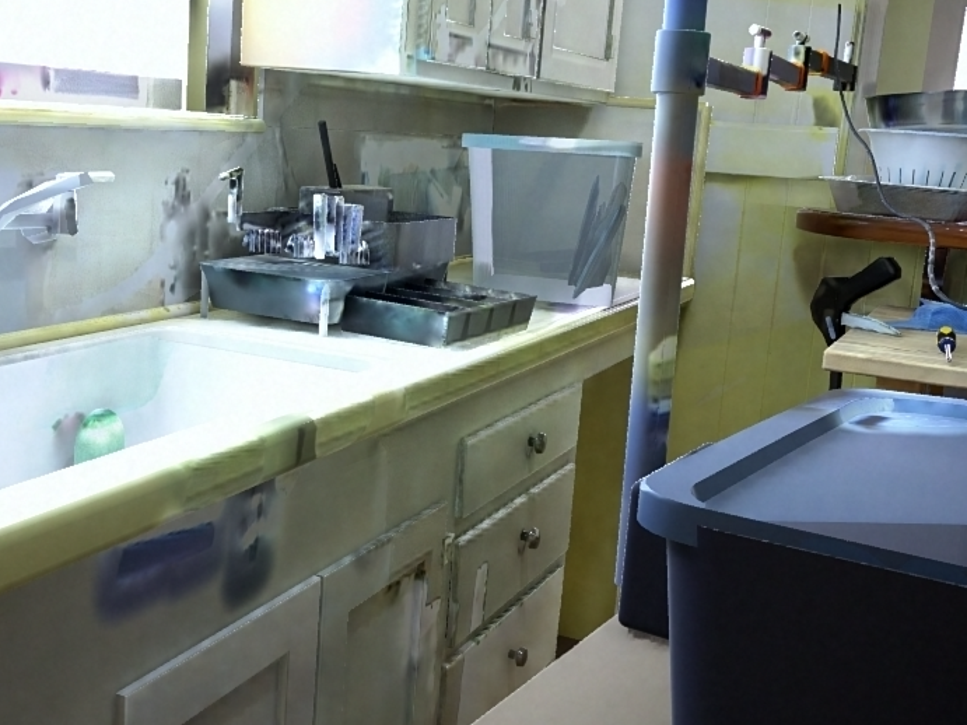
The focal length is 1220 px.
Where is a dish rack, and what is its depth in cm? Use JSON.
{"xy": [305, 255], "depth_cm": 165.9}
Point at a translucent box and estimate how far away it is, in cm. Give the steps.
Pixel: (546, 244)
Edges: (544, 300), (553, 137)
Size in pixels = √((553 − 544)² + (300 − 137)²) = 163 px
Real size ≈ 25.6 cm
Distance = focal length × real size ÷ size in pixels = 1220 × 25.6 ÷ 163 = 191.6 cm
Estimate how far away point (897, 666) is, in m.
0.601
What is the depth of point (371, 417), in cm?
119.6
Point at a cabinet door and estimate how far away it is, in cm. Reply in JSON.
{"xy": [351, 657], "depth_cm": 131.2}
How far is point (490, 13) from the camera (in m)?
1.806
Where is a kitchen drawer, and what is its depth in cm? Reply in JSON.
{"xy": [552, 419], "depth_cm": 178.5}
